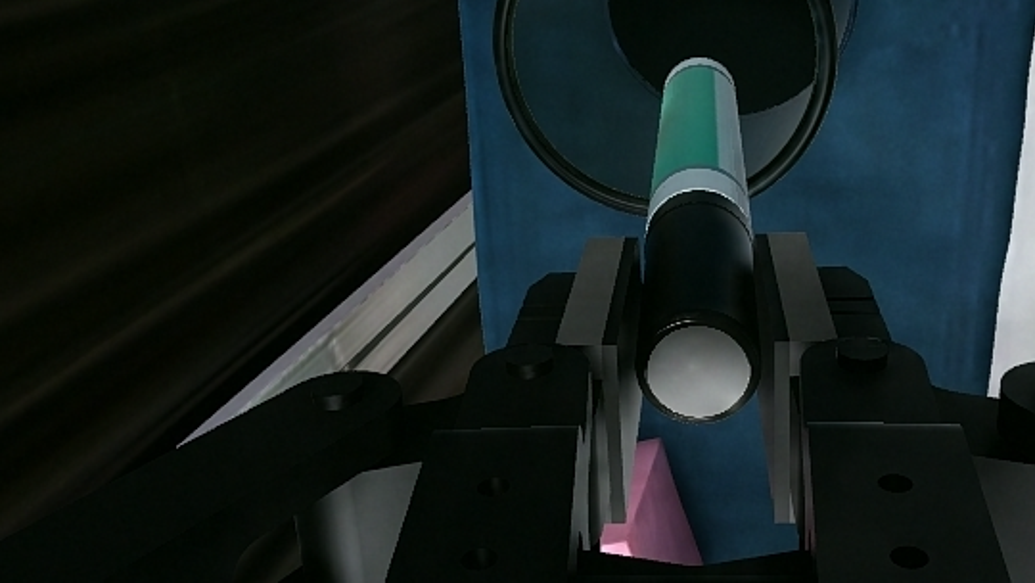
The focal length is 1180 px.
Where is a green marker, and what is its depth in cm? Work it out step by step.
Pixel: (683, 142)
Edges: (657, 144), (741, 142)
Span in the image = sqrt((741 - 657)**2 + (144 - 142)**2) = 84 px
Real span ~ 1.5 cm
Distance = focal length * real span / span in the image = 1180 * 1.5 / 84 = 21.1 cm
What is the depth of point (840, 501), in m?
0.083
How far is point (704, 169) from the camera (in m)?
0.184
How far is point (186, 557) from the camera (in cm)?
9.3
